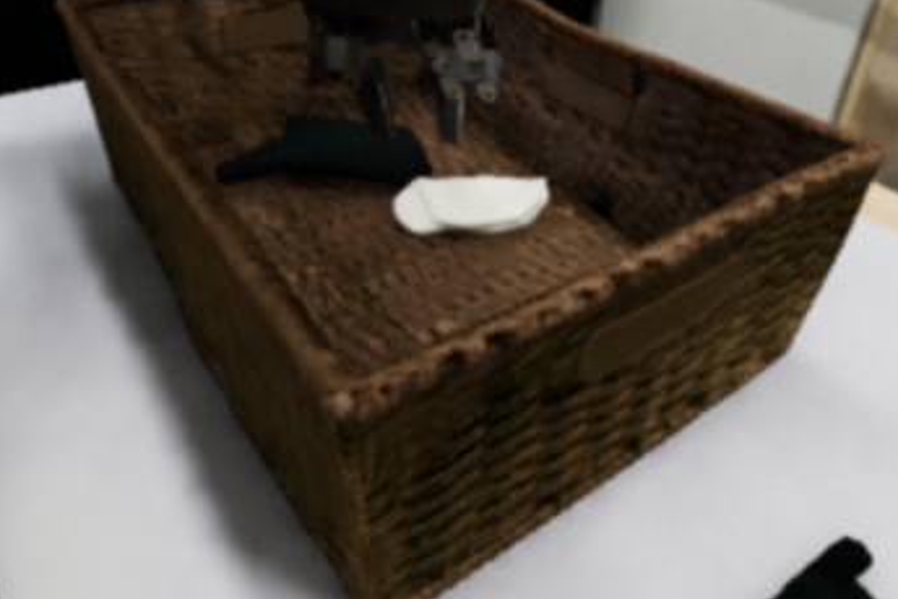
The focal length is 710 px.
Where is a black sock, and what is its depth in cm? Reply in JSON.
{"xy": [316, 139], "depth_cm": 49.1}
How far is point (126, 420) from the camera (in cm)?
32.0
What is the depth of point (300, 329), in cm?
19.4
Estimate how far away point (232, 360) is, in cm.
29.6
